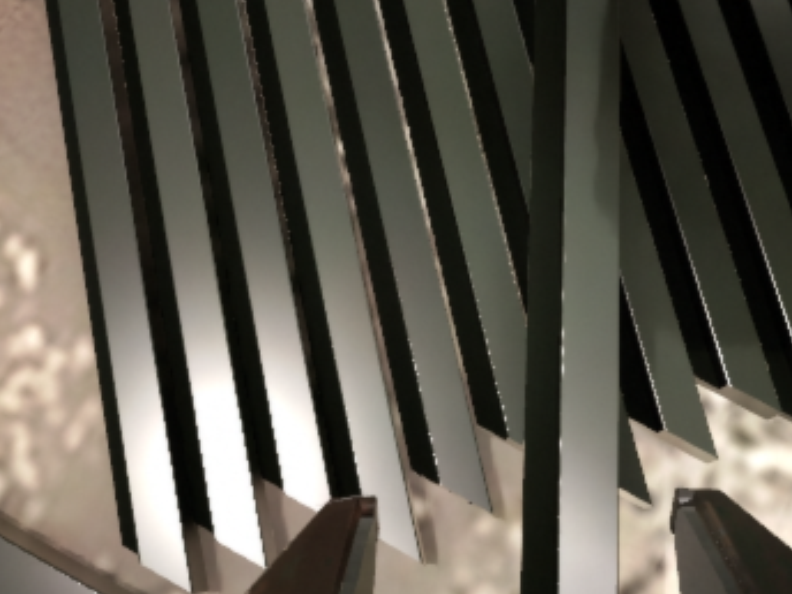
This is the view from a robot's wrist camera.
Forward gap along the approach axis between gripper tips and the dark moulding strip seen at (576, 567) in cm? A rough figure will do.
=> 1 centimetre
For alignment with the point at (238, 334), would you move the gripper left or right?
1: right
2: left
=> 2
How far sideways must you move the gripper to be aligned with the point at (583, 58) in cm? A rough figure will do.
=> 1 centimetre right
